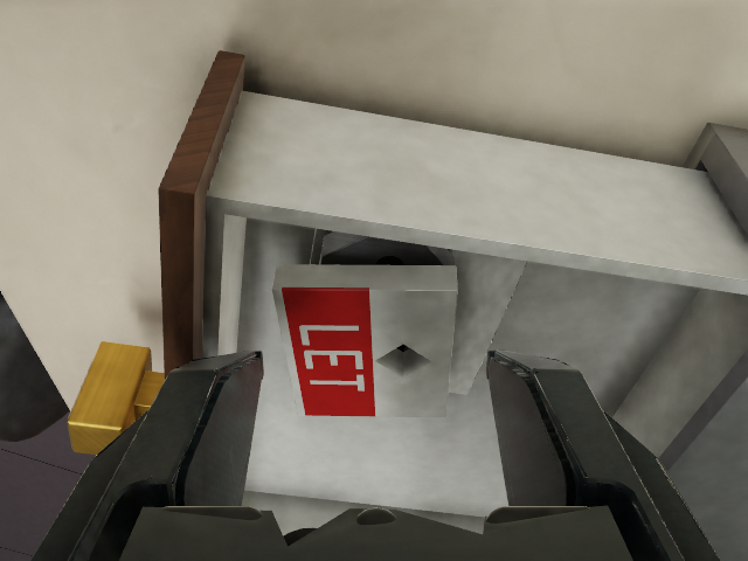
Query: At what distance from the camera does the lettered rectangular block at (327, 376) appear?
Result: 15.4 centimeters
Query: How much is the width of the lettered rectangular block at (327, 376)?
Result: 3.6 centimeters
